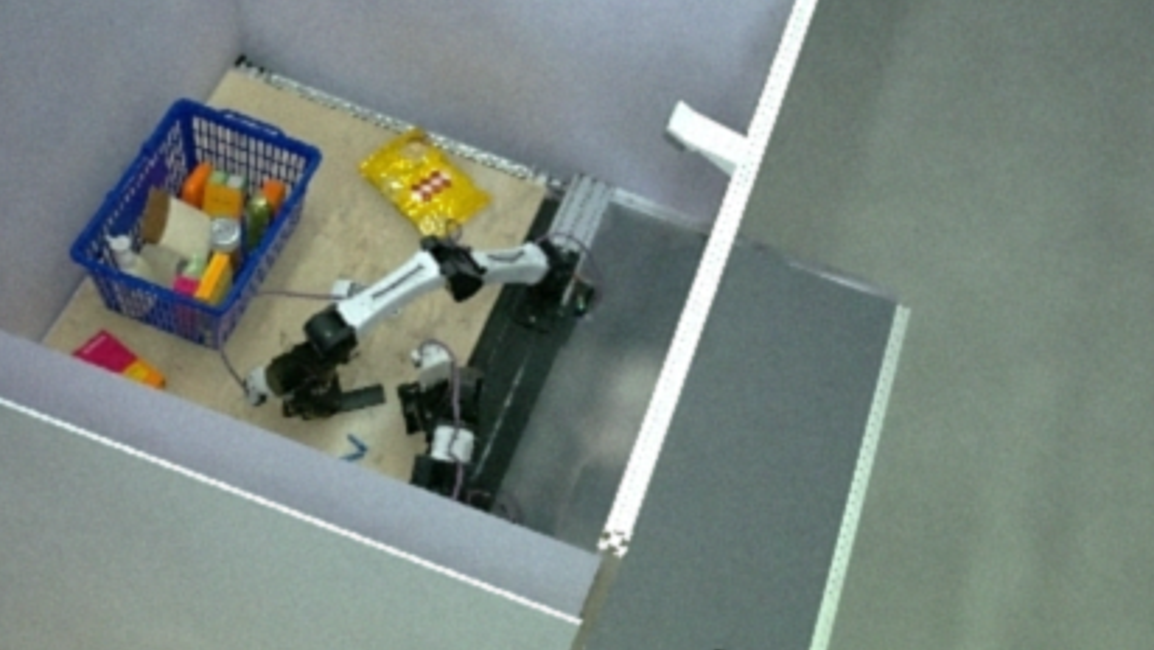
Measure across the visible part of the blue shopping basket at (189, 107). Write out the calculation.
True span ≈ 31.4 cm
Edges: (128, 171), (271, 269)
Span in the image = √((271 − 128)² + (269 − 171)²) = 173 px
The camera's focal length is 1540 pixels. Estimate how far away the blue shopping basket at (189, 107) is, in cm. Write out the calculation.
Distance from the camera = focal length × true span / span in the image = 1540 × 31.4 / 173 = 279.5 cm
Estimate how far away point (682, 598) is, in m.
2.72
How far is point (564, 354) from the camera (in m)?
2.95
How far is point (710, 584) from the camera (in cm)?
274.2
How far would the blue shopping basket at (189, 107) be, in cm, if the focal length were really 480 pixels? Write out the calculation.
Distance from the camera = focal length × true span / span in the image = 480 × 31.4 / 173 = 87.1 cm
